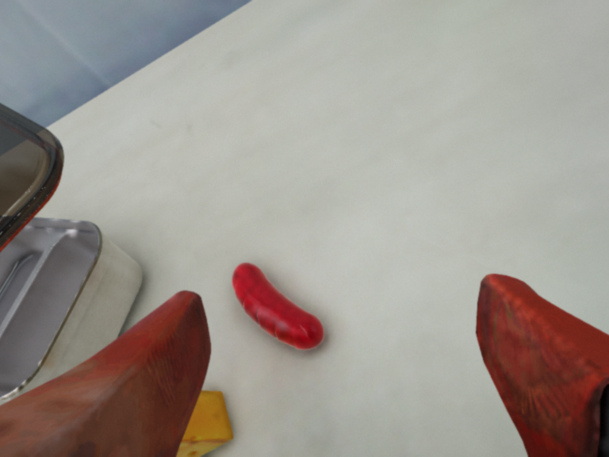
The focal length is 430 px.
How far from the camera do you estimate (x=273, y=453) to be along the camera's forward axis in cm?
27.9

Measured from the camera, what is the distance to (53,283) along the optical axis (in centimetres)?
39.8

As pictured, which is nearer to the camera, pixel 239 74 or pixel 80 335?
pixel 80 335

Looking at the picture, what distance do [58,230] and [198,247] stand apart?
13.1 centimetres

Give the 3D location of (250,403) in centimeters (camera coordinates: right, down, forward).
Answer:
(-3.8, 12.3, 30.3)

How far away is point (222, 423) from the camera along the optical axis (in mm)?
295

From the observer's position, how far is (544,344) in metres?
0.083

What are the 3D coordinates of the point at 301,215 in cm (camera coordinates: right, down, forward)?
(-0.2, -1.1, 36.9)

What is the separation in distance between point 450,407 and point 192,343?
0.641 ft

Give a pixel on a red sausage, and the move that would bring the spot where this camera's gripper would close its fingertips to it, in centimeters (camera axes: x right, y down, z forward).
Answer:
(268, 316), offset (-3.5, 3.8, 17.7)

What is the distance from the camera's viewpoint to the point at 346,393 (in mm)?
279

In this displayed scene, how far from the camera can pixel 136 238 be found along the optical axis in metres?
0.438

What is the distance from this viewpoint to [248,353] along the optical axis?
32.3 centimetres

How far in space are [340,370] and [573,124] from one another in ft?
0.817

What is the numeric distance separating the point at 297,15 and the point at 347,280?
14.59 inches

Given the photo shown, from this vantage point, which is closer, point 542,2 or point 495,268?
point 495,268

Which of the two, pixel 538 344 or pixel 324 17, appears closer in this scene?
pixel 538 344

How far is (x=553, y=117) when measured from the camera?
0.318 meters
